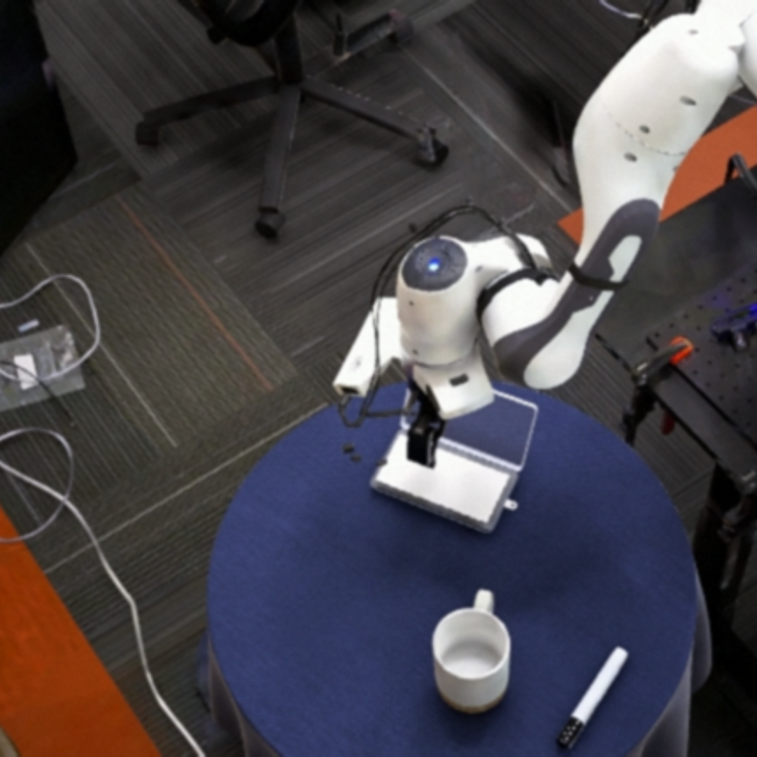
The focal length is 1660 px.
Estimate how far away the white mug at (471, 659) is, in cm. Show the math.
Physical size ≈ 12.7 cm
Edges: (471, 608), (471, 713)
Apparent size = 713 - 608 = 105 px
Distance from the camera = focal length * physical size / apparent size = 1660 * 12.7 / 105 = 200.8 cm
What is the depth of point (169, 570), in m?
2.928
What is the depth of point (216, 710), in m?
2.169
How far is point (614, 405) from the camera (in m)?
3.053
